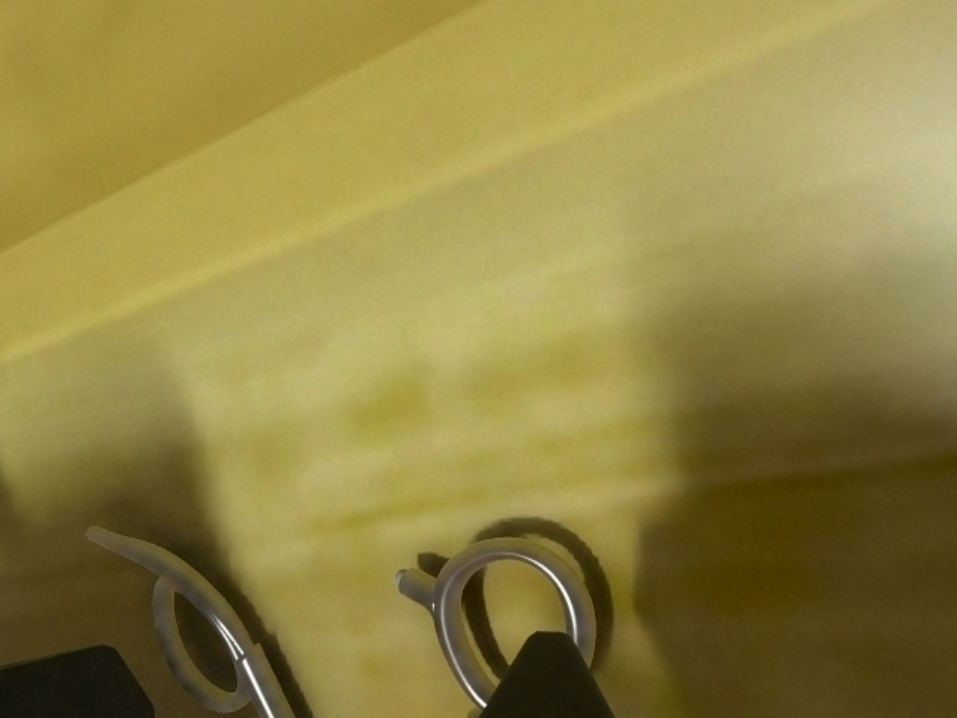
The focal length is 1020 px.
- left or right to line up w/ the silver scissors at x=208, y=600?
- Should be left.
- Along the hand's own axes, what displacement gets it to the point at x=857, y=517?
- Go 36 mm to the right, 14 mm up and 12 mm forward.
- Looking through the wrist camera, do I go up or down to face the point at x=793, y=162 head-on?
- Up, toward the point at x=793, y=162.
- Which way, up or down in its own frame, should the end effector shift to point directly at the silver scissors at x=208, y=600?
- In the gripper's own frame, the vertical direction toward the silver scissors at x=208, y=600 is down.
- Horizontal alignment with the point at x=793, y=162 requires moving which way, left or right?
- From what I can see, right.
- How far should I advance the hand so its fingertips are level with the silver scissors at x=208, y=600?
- 51 mm or so.
